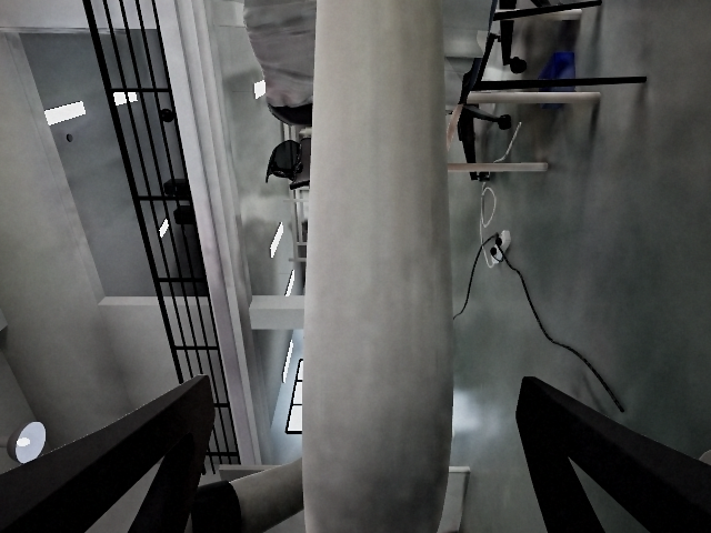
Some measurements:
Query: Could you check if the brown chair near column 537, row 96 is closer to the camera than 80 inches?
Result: yes
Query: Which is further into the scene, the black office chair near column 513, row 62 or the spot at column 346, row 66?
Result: the black office chair near column 513, row 62
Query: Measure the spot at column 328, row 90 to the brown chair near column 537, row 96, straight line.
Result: 49.7 inches
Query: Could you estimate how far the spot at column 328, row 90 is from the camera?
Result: 4.0 inches
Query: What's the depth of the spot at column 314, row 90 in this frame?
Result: 4.3 inches
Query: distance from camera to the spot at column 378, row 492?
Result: 3.3 inches
